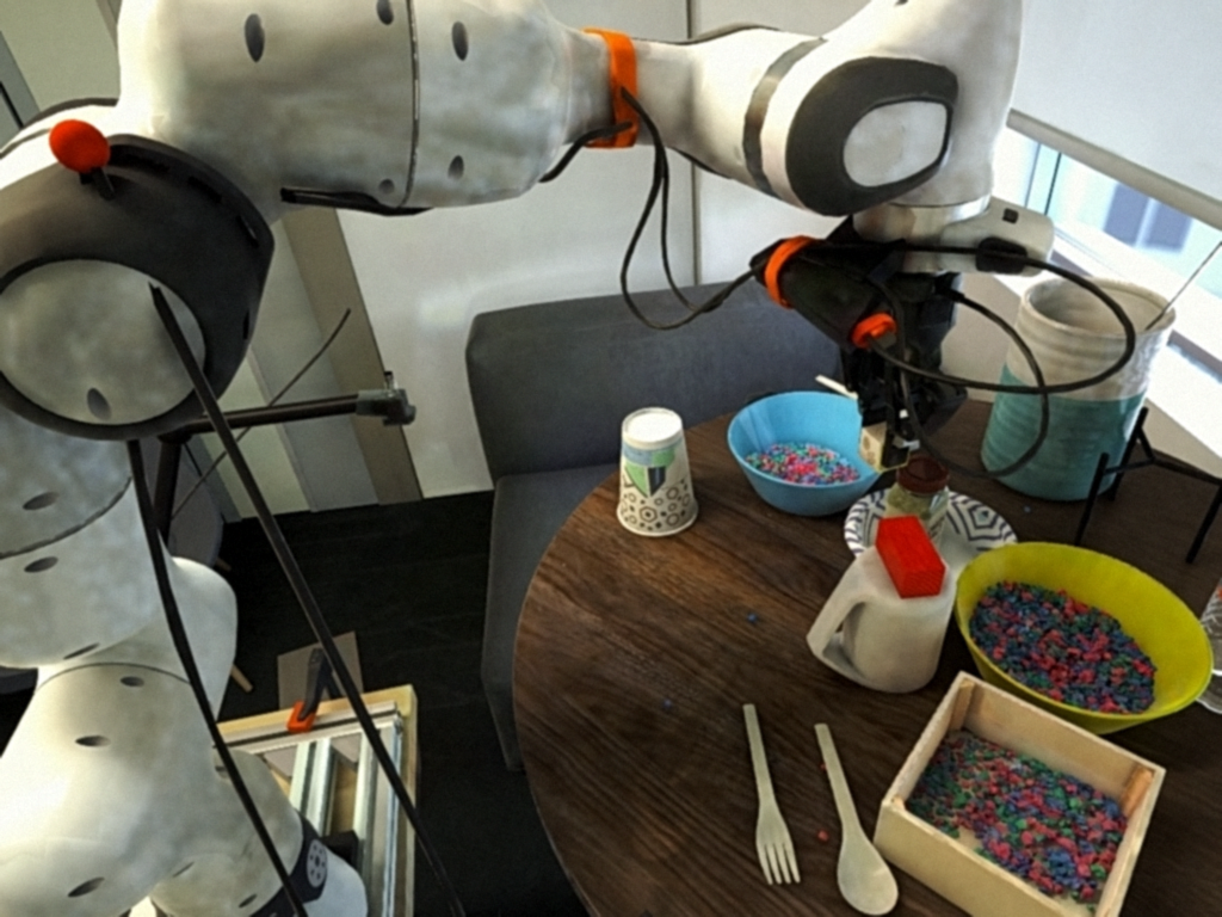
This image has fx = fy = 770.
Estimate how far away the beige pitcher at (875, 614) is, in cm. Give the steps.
Actual size: about 9.1 cm
Endpoints: (827, 602), (944, 632)
Size in pixels = sqrt((944 - 827)^2 + (632 - 602)^2) = 121 px
Depth = focal length * actual size / size in pixels = 770 * 9.1 / 121 = 57.9 cm
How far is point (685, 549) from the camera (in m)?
0.793
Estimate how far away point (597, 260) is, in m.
2.153
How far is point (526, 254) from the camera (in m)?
2.126
